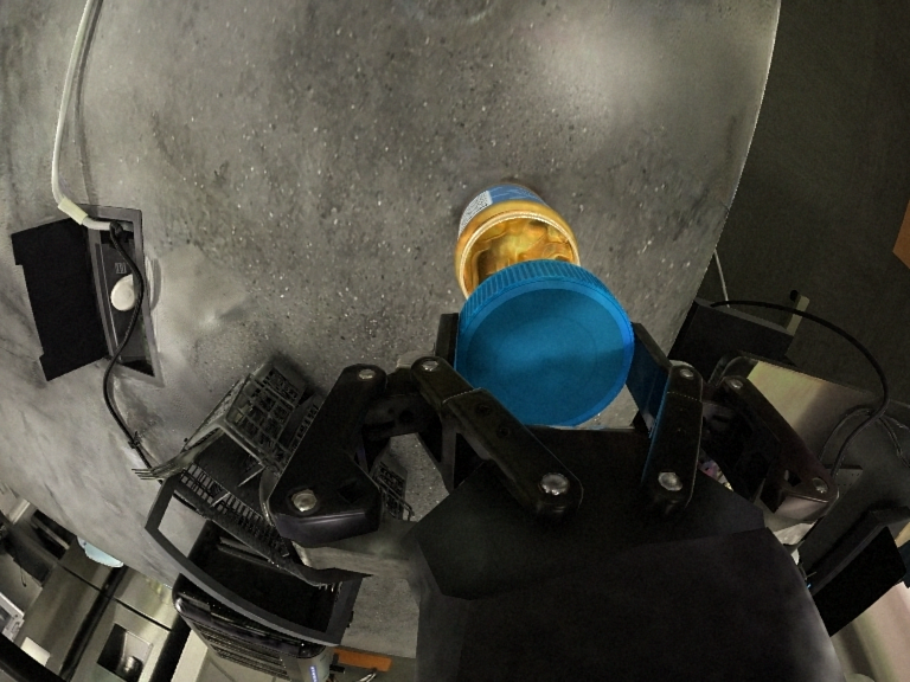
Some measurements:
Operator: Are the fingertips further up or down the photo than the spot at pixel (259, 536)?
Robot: up
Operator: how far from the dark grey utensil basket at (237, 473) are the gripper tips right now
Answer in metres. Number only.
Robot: 0.33
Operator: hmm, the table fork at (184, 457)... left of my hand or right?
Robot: left
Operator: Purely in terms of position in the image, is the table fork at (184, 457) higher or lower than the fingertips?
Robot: lower
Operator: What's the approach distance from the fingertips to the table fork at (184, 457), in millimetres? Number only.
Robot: 40
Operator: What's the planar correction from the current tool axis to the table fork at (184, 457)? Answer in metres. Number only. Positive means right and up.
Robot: (-0.27, -0.15)
